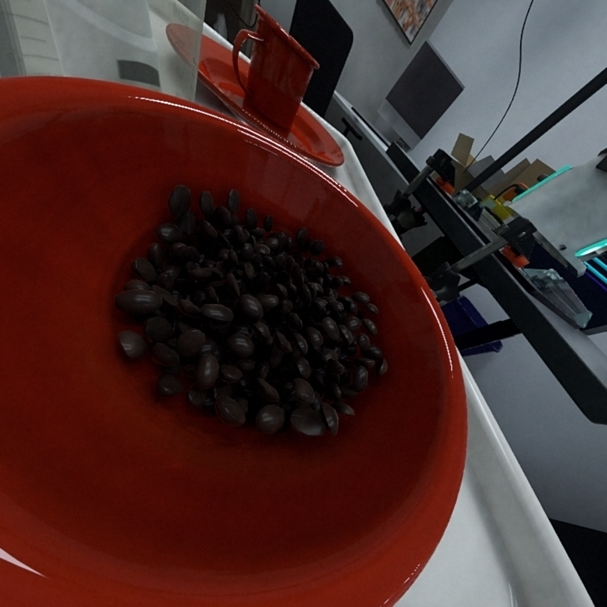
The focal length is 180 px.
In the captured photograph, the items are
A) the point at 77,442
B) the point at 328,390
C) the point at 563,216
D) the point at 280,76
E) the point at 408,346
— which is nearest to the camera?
the point at 77,442

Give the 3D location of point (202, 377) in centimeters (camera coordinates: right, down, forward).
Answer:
(-3.1, 2.2, 5.5)

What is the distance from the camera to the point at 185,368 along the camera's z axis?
61 millimetres

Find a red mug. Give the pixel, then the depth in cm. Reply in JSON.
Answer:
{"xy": [272, 49], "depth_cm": 21.9}

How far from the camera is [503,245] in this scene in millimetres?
235

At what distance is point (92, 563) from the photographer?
0.064 feet

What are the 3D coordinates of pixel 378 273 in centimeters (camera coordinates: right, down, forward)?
(5.1, -2.0, 12.3)

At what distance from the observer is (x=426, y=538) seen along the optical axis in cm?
3.6

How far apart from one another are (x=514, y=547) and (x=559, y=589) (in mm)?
15

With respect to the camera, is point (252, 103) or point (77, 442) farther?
point (252, 103)

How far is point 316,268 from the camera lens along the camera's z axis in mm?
115

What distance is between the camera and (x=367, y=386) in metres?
0.090

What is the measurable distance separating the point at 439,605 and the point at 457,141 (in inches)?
60.94

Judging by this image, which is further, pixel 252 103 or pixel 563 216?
pixel 563 216

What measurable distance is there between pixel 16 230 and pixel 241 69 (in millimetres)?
441

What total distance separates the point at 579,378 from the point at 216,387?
1.062 ft

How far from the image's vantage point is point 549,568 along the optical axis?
3.62 inches

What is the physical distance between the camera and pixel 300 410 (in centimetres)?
6.1
